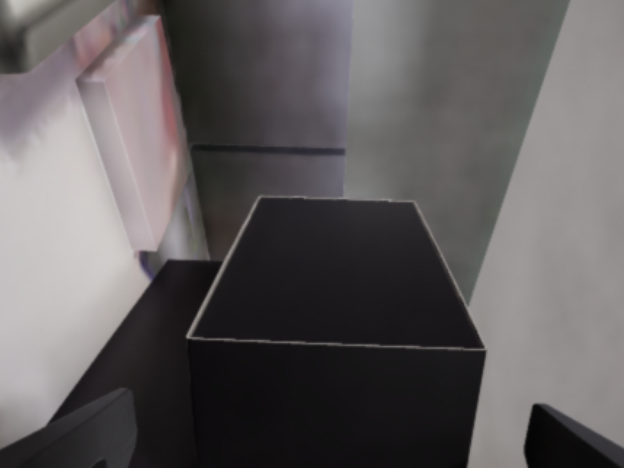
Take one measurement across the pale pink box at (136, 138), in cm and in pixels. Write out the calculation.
Physical size ≈ 8.1 cm
Opposite edges: (115, 37), (159, 243)
Apparent size = √((159 - 115)² + (243 - 37)²) = 211 px
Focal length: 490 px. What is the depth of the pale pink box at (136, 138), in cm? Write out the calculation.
Depth = focal length · physical size / apparent size = 490 · 8.1 / 211 = 18.8 cm
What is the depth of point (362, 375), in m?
0.099
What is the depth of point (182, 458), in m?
0.135
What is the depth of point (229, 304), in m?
0.110
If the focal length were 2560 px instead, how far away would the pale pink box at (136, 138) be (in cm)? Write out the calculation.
Depth = focal length · physical size / apparent size = 2560 · 8.1 / 211 = 98.3 cm
